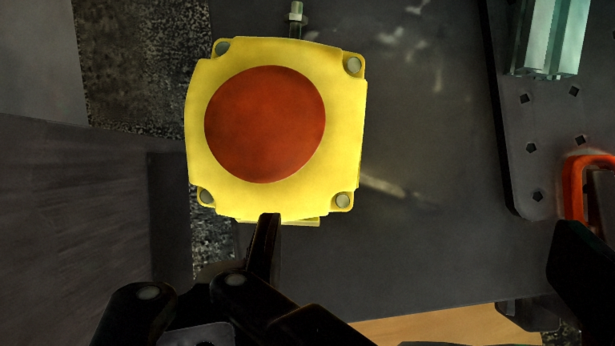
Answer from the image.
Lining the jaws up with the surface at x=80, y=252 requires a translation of 10.8 inches to the left and 7.1 inches down.
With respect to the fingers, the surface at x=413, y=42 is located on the right.
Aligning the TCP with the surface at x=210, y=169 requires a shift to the left.
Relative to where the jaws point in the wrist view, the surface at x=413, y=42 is 1.9 inches up.
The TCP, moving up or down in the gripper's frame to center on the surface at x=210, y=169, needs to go 0.4 inches up.
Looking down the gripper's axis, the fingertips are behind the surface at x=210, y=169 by 1.0 inches.
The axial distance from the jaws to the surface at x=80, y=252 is 11.6 inches.
